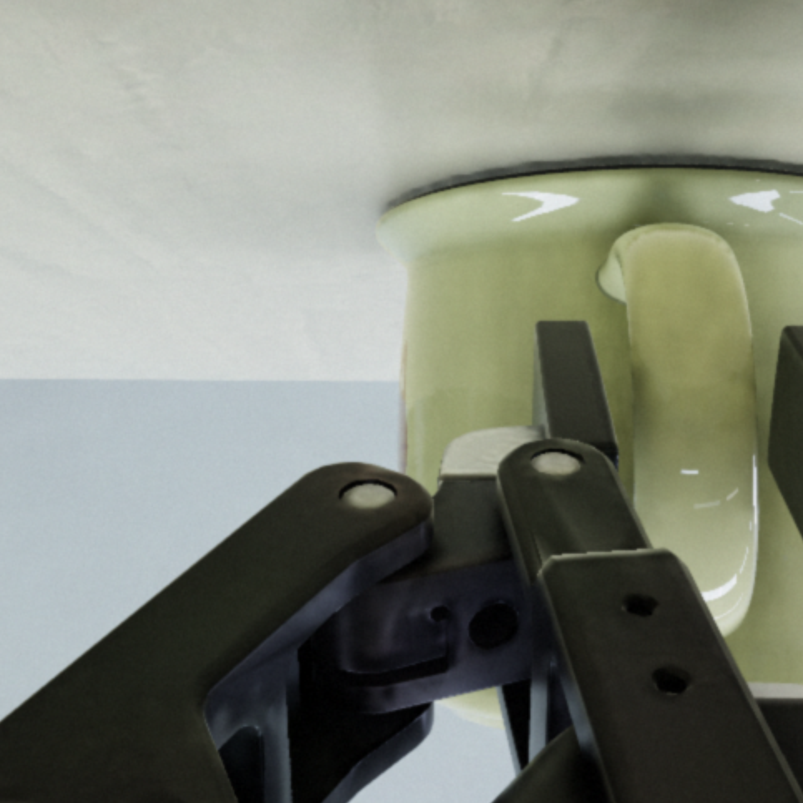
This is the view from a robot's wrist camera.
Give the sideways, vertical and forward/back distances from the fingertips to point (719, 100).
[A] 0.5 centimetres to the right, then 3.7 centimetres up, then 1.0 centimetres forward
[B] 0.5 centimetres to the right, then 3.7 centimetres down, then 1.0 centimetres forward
[A]
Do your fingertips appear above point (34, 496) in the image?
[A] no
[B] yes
[B]
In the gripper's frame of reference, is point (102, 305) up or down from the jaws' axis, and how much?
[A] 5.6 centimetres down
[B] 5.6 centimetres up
[A]
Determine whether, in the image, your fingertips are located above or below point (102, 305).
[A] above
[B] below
[B]
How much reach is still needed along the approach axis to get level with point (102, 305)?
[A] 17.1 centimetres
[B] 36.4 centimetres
[A]
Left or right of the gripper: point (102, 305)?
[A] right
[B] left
[B]
